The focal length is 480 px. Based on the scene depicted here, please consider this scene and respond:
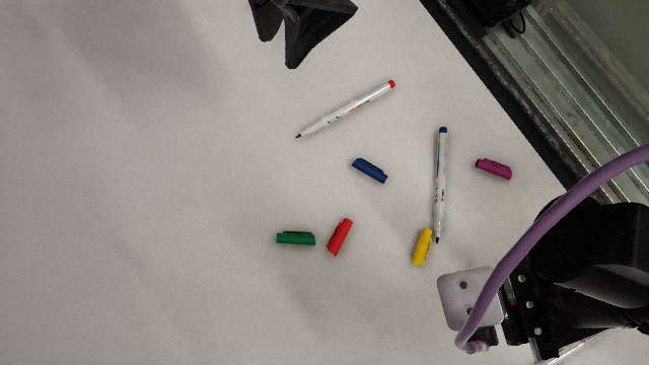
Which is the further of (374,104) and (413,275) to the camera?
(374,104)

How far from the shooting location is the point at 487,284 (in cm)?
21.9

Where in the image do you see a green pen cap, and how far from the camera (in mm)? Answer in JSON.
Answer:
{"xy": [285, 237], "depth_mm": 502}

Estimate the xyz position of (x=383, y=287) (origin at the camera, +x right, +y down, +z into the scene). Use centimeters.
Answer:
(6.4, 11.2, 51.1)

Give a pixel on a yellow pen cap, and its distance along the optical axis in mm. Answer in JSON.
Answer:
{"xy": [421, 257], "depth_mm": 510}

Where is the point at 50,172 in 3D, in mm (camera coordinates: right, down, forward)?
(-291, -10, 506)

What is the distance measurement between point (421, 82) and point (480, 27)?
0.367ft

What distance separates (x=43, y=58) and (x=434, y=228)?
1.567ft

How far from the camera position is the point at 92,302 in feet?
1.568

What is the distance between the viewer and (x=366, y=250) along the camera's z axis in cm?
51.9

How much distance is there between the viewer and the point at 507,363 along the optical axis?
0.504 meters

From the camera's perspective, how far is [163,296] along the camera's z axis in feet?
1.595

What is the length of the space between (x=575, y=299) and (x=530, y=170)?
0.240 meters

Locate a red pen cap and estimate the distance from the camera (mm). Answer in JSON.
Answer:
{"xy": [336, 246], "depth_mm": 504}

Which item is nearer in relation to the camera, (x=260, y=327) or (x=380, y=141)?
(x=260, y=327)

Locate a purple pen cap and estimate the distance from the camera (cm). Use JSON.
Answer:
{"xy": [505, 171], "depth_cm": 54.6}

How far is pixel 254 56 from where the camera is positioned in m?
0.563

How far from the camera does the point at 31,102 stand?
0.522m

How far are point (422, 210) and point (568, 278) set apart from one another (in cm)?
26.6

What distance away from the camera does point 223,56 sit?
559mm

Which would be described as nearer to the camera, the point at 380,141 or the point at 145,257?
the point at 145,257

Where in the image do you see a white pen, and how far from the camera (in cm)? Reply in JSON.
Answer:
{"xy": [363, 100], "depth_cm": 55.1}

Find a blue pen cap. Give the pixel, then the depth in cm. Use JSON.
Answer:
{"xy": [370, 170], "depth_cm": 53.0}
